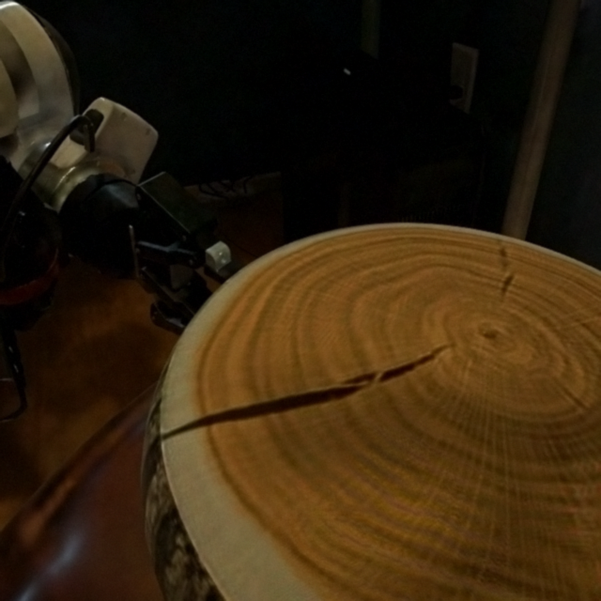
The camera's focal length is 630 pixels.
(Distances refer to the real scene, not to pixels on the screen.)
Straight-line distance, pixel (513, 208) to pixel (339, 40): 72.6 centimetres.
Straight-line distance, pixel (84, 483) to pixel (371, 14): 127.3 centimetres.
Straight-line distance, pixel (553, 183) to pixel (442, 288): 81.5 centimetres.
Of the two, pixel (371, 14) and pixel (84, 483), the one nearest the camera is pixel (84, 483).
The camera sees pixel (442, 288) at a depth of 42.0 centimetres.
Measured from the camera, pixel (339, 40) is 150.8 centimetres away.
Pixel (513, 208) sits 101.7 centimetres from the camera.
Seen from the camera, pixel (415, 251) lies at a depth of 45.2 centimetres.
